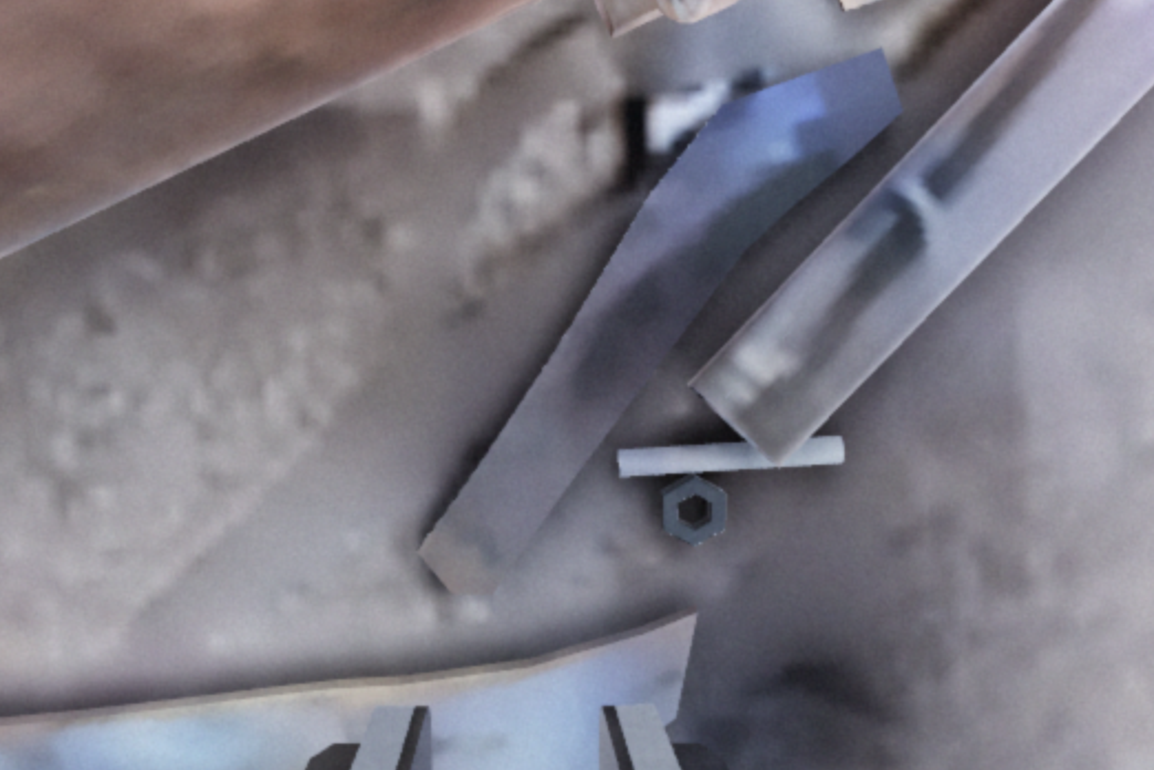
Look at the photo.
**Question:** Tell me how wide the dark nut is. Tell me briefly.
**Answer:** Roughly 14 mm.

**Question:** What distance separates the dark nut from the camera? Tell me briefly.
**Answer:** 270 mm.

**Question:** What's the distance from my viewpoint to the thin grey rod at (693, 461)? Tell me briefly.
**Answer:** It's roughly 269 mm from the lens.

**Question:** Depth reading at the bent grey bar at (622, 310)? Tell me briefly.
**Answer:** It's 267 mm away.

